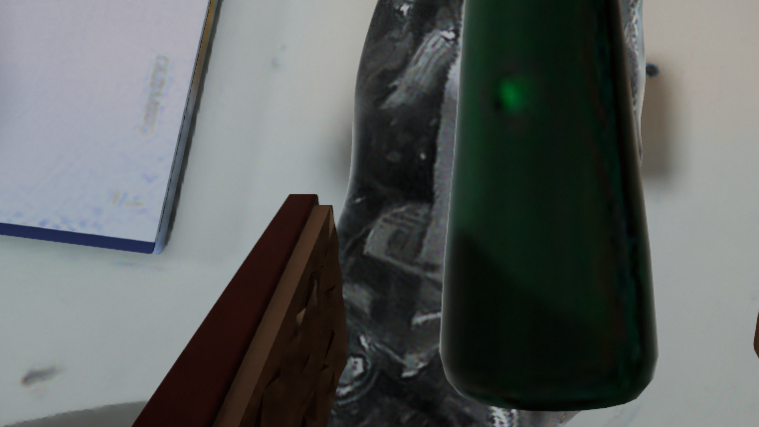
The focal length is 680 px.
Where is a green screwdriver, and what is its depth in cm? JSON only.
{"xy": [512, 344], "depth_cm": 8.8}
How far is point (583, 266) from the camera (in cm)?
8.8
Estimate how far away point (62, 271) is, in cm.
30.7
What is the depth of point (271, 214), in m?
0.331
